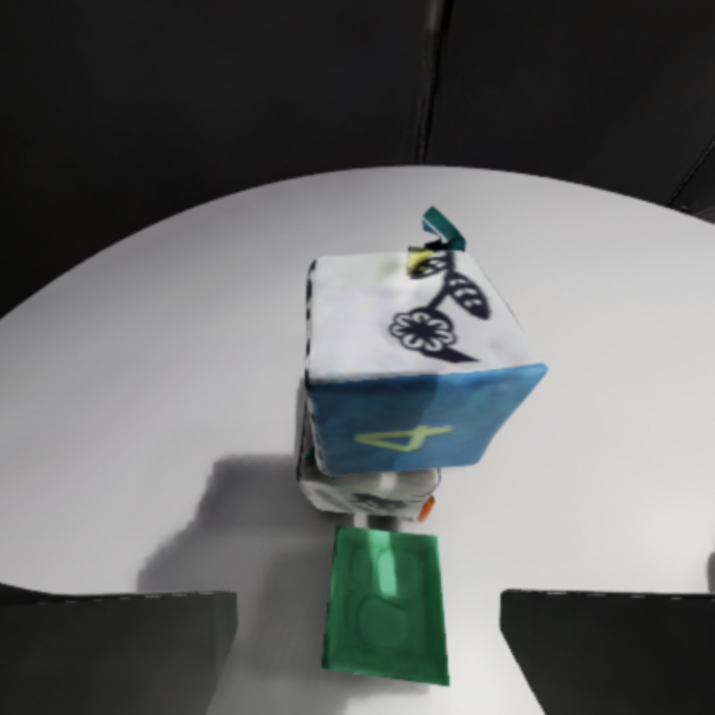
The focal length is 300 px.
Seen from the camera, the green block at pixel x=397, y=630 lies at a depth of 13.8 centimetres.
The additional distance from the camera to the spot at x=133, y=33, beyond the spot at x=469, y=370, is 37.6 centimetres.
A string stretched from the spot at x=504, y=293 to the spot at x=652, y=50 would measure 117.0 centimetres.
